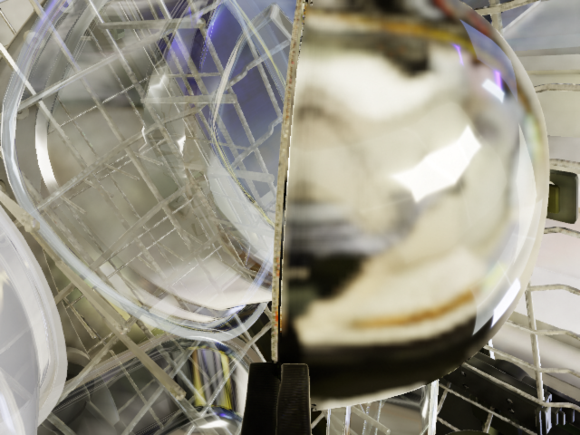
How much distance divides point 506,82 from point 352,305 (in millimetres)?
74

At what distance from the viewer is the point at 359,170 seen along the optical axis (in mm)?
105

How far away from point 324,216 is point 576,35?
3.408 feet

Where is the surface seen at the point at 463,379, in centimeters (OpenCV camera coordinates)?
(15.5, 14.5, 39.7)

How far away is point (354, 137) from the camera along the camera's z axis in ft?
0.344

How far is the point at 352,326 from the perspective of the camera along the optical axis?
0.116 meters

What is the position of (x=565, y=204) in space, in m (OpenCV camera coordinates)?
(0.149, -0.007, 0.240)

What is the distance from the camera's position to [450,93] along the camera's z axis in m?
0.112

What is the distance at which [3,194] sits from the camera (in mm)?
180

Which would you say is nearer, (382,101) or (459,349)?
(382,101)

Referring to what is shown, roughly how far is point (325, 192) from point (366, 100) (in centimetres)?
2.4

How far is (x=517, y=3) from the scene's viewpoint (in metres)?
0.188

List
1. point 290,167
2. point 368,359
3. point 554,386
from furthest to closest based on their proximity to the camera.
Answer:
point 554,386 → point 368,359 → point 290,167

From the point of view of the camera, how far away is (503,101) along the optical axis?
0.119 meters

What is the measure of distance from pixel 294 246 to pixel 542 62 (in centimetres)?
93.9

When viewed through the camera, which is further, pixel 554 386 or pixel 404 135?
pixel 554 386

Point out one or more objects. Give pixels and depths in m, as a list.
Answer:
- steel bowl [387,274]: 0.110 m

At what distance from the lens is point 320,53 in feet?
0.352
